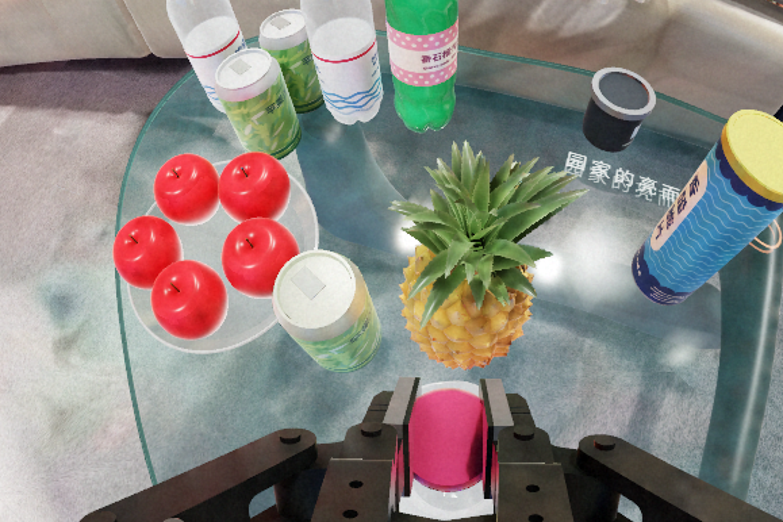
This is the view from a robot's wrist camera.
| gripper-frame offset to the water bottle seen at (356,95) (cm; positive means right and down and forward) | [-9.9, -17.2, 34.4] |
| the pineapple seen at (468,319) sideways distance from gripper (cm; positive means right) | 0.9 |
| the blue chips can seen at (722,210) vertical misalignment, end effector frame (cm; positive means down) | -6.4 |
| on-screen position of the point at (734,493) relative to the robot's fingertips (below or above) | below |
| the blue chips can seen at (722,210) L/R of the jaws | right |
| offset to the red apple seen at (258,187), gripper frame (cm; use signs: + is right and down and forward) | [-17.0, -8.0, 26.5] |
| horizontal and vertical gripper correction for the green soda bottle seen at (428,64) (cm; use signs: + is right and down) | [-2.4, -18.8] |
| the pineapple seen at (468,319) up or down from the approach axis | down |
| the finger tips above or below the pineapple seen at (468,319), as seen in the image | below |
